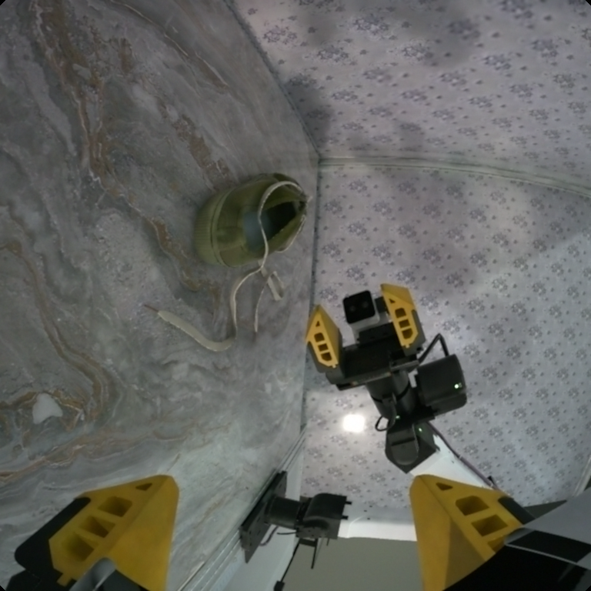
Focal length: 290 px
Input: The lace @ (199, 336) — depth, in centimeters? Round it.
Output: 26
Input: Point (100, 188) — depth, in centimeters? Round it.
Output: 14
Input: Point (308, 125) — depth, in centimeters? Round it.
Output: 56
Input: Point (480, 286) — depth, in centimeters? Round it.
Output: 62
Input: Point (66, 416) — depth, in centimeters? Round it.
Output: 12
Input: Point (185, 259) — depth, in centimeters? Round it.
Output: 24
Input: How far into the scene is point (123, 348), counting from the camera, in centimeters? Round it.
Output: 17
